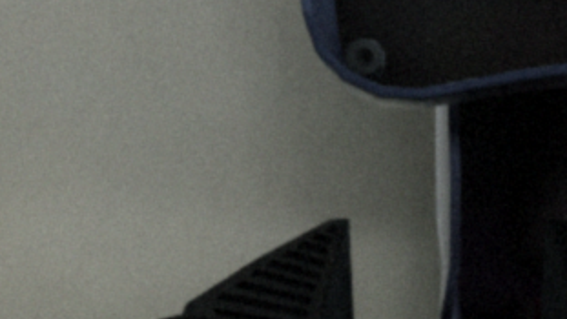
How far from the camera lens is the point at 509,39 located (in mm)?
177

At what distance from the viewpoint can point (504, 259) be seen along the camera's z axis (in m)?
0.26

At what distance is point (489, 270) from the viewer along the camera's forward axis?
0.26 metres

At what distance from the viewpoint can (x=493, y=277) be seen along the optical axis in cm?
26.1

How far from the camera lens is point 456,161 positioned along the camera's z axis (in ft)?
0.61

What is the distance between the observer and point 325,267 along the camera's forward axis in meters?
0.17

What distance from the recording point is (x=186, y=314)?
15.9 centimetres
